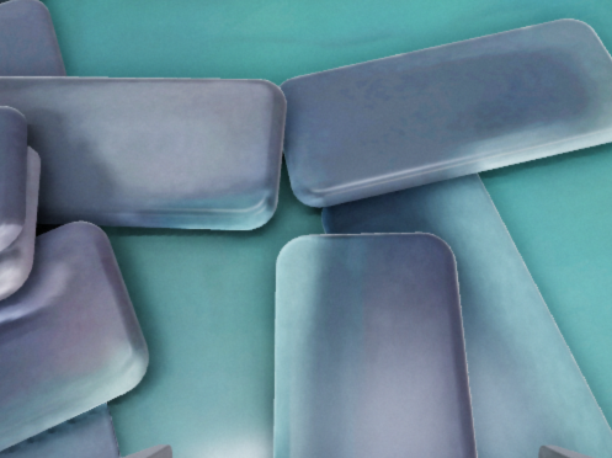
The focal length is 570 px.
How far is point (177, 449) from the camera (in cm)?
16.7
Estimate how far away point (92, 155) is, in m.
0.188
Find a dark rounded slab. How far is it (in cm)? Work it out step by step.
Position in the image: (349, 420)
Edges: (274, 421), (474, 421)
Size in pixels = 474 - 274 = 200 px
Actual size ≈ 5.4 cm
Distance = focal length · actual size / size in pixels = 570 · 5.4 / 200 = 15.4 cm
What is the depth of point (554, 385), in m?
0.163
